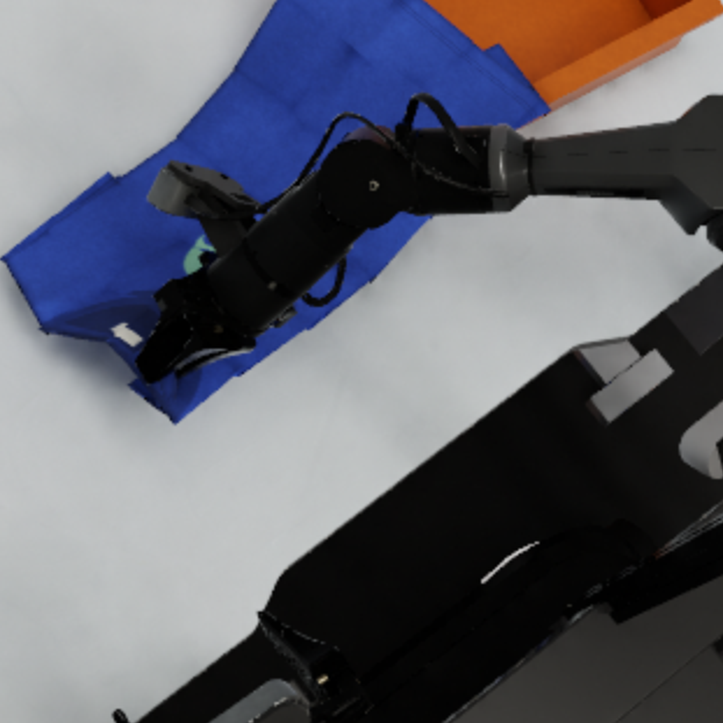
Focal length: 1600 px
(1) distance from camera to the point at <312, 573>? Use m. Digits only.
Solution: 2.0
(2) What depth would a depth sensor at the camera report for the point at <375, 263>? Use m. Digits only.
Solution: 1.3
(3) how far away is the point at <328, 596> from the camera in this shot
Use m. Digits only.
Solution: 2.0
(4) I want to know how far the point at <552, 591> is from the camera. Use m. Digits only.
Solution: 1.9
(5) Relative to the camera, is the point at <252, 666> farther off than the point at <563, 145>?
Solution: Yes.
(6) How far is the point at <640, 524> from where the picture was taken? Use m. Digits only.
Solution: 2.1
